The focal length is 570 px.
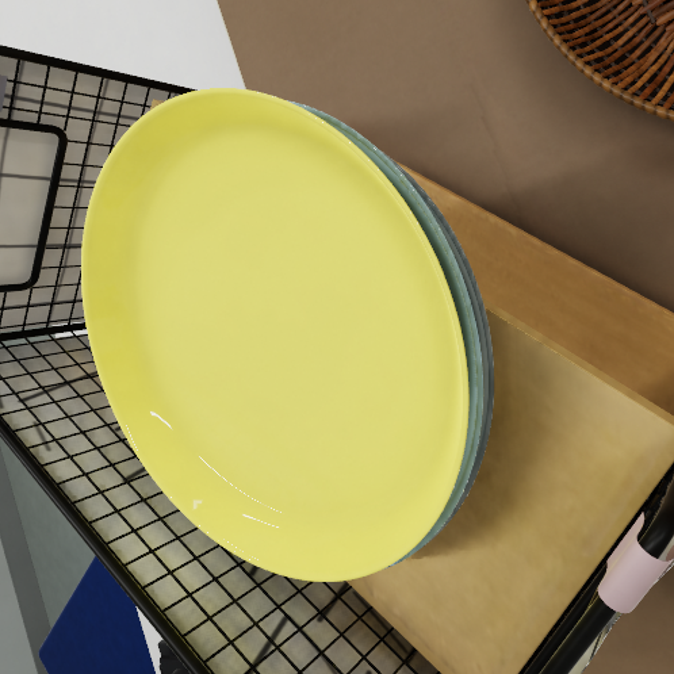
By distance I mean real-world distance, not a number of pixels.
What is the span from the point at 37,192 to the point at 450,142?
23.9 centimetres

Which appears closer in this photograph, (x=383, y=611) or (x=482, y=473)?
(x=482, y=473)

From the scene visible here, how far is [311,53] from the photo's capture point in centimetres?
40.1

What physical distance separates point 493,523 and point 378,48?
1.015 feet

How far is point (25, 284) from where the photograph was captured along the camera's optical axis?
31.7 cm

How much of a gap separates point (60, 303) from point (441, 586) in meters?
0.25

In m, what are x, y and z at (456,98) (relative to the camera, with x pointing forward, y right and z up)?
(0.345, 0.078, 0.157)

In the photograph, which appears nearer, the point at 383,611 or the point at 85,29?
the point at 383,611

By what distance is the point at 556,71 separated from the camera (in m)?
0.31

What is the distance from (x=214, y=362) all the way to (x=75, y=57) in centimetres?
47.8

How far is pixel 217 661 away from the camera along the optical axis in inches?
9.28

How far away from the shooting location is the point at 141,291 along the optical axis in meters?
0.27

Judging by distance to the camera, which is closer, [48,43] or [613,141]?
[613,141]

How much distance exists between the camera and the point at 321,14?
15.32 inches

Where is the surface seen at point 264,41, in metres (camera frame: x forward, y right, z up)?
(0.424, -0.055, 0.234)

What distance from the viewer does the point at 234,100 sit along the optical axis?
0.18 meters

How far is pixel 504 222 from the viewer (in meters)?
0.34

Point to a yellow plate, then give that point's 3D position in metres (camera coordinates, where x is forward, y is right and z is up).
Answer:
[213, 259], at (0.235, -0.049, 0.034)
